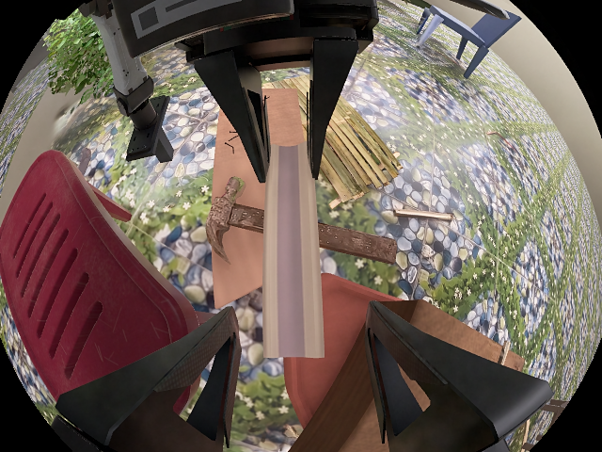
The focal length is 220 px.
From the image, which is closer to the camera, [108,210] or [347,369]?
[347,369]

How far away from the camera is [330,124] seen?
2.177 ft

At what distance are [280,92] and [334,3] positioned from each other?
1.320ft

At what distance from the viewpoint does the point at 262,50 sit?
0.277ft

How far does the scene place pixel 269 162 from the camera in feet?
0.448

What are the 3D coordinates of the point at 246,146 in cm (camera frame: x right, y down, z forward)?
(-3.0, -4.4, 11.3)

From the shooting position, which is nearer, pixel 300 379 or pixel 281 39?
pixel 281 39

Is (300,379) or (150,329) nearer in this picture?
(150,329)

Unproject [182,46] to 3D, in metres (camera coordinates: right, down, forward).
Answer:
(-0.061, -0.092, 0.075)

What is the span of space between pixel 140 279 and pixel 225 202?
15.4 centimetres

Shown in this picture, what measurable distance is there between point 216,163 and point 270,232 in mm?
274

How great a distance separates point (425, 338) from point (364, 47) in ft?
0.468

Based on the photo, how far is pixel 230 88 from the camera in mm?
87

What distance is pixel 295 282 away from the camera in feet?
0.365

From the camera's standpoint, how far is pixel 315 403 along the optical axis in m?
0.212

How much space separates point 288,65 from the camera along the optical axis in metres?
0.122

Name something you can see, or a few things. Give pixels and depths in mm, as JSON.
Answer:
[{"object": "rusty brown hammer", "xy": [223, 205], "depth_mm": 288}, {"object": "potted plant", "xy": [111, 90], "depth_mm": 553}, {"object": "blue chair", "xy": [479, 56], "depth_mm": 889}]

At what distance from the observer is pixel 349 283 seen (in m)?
0.258
